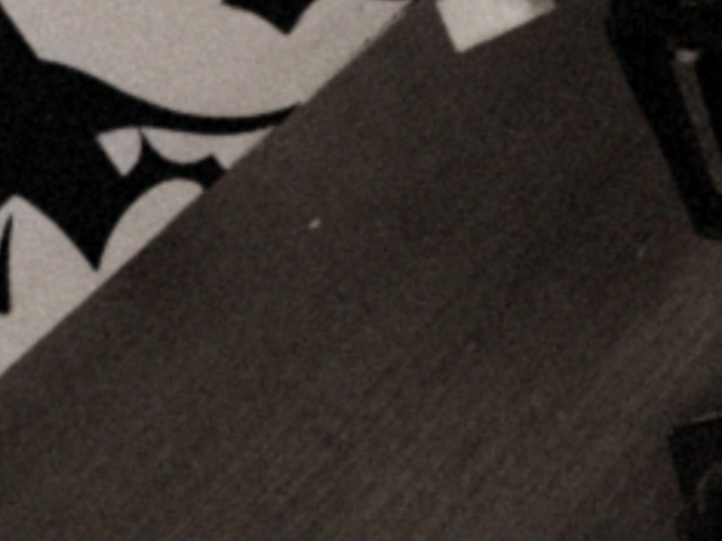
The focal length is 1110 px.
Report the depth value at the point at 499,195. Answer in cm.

about 65.2 cm

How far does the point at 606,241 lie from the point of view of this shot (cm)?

about 59.3 cm

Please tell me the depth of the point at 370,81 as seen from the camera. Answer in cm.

about 79.3 cm

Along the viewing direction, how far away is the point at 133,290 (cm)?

about 72.1 cm

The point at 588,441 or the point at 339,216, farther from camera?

the point at 339,216

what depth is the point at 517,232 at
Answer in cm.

about 62.4 cm

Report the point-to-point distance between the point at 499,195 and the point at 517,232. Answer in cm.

about 3.7 cm

